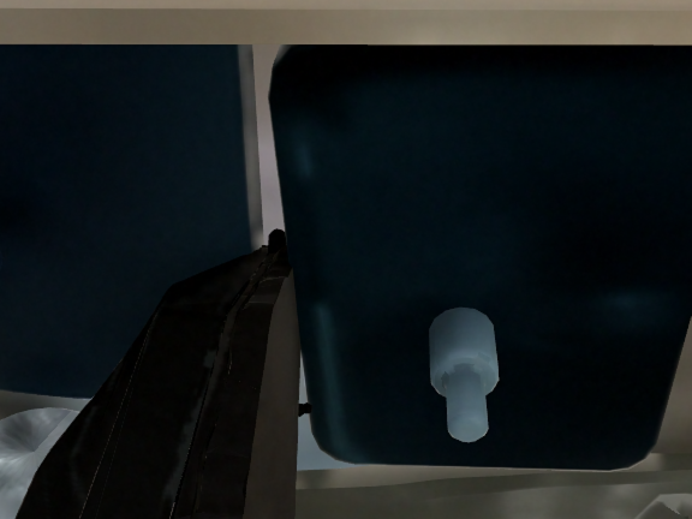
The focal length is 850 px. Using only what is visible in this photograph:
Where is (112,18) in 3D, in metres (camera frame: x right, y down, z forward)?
(-0.013, -0.013, 0.048)

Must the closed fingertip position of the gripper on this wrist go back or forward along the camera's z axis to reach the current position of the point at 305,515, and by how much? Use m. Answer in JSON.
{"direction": "forward", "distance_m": 0.018}

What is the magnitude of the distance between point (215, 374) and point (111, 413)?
0.036 feet

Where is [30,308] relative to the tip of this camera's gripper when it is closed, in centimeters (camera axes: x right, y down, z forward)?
(-5.7, 0.6, 0.2)

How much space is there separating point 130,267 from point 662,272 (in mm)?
62

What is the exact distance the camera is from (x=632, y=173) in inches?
3.39

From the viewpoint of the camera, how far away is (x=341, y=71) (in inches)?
3.23

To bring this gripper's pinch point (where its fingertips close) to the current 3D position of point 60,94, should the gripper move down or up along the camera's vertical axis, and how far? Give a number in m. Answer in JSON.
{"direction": "up", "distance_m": 0.017}

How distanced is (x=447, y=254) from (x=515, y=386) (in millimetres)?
22

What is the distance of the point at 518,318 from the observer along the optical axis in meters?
0.098

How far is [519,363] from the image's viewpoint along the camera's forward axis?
10.2 cm

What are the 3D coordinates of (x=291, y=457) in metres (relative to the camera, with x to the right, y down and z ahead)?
(-0.006, 0.021, 0.090)

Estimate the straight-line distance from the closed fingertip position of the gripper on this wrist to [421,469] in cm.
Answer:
3.8

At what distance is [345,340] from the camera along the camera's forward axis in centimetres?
10.2

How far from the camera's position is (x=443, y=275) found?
9.5 cm

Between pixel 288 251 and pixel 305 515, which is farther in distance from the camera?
pixel 305 515

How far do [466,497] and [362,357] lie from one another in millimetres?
32

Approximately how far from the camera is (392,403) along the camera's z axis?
10.7 cm

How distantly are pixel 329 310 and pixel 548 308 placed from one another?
25 mm

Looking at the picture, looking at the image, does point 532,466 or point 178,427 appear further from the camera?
point 532,466

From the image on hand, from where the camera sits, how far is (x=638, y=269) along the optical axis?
9.3 centimetres

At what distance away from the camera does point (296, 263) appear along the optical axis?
0.096 meters

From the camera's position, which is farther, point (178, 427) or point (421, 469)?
point (421, 469)

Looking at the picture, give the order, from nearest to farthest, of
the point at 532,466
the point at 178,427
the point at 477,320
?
the point at 178,427 → the point at 477,320 → the point at 532,466

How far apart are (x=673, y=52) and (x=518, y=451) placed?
0.056 meters

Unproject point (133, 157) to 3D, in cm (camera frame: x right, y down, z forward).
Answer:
(-2.3, -1.1, 9.5)

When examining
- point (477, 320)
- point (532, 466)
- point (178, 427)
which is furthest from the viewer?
point (532, 466)
